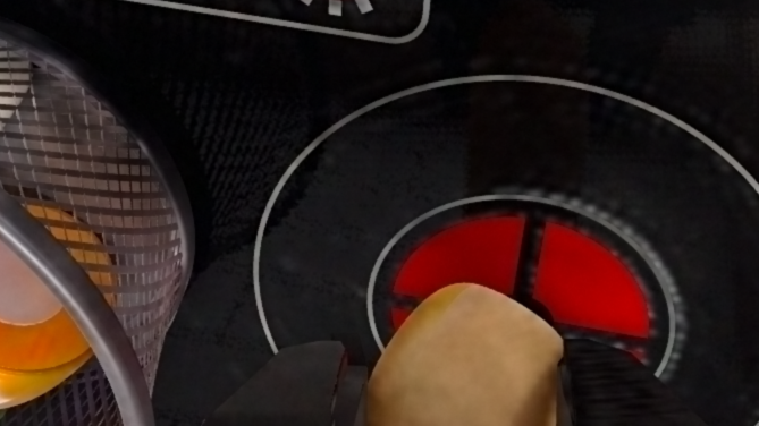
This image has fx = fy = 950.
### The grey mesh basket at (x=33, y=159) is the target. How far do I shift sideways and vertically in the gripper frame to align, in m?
left: 0.082 / up: 0.029

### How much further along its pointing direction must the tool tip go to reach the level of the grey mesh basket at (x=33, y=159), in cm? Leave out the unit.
5.0

